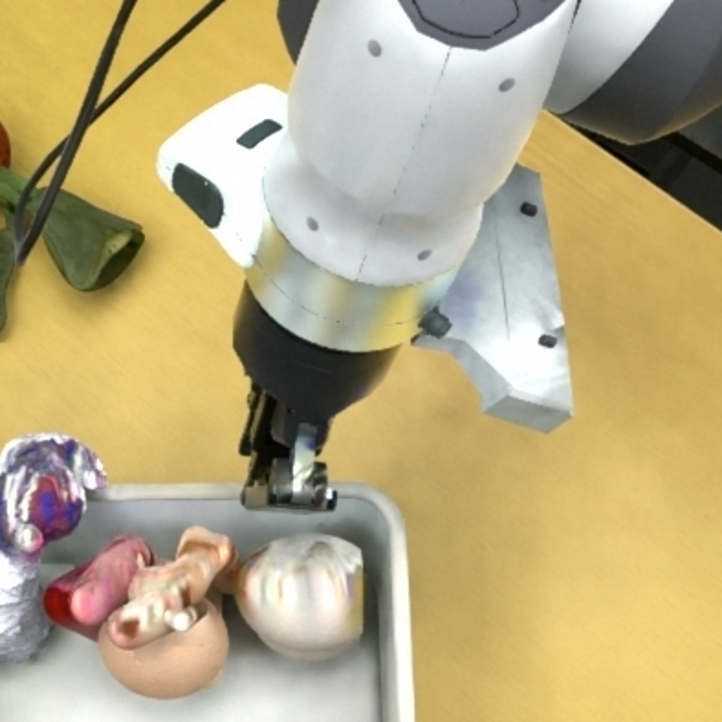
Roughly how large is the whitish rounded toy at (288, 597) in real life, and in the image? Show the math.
Physical span ≈ 6.7 cm
Edges: (235, 597), (362, 597)
Span in the image = 362 − 235 = 127 px
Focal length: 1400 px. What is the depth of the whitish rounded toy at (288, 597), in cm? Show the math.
Depth = focal length × physical span / span in the image = 1400 × 6.7 / 127 = 73.9 cm
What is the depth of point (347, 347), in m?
0.573
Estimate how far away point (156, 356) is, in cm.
95.9
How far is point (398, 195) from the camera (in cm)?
49.2
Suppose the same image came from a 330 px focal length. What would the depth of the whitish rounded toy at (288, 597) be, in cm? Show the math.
Depth = focal length × physical span / span in the image = 330 × 6.7 / 127 = 17.4 cm
